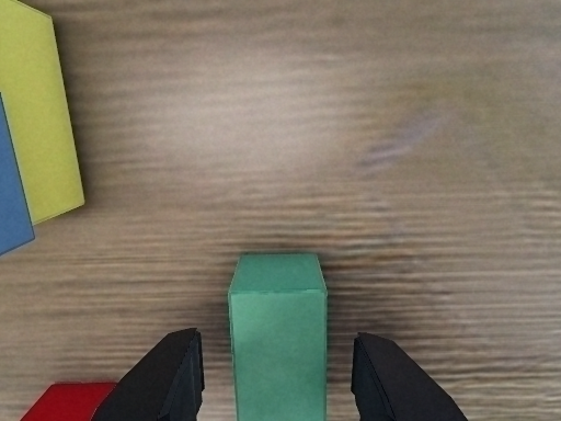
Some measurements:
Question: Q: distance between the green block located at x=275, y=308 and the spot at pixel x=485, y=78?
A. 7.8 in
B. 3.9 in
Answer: B.

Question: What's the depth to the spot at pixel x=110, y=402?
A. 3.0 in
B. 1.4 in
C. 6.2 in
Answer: A.

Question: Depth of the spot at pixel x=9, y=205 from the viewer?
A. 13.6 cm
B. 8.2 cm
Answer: B.

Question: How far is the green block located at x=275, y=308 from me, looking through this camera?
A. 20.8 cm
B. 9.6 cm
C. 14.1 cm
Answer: B.

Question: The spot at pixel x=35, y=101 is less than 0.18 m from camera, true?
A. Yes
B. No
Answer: A.

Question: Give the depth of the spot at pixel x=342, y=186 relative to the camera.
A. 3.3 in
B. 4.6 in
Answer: B.

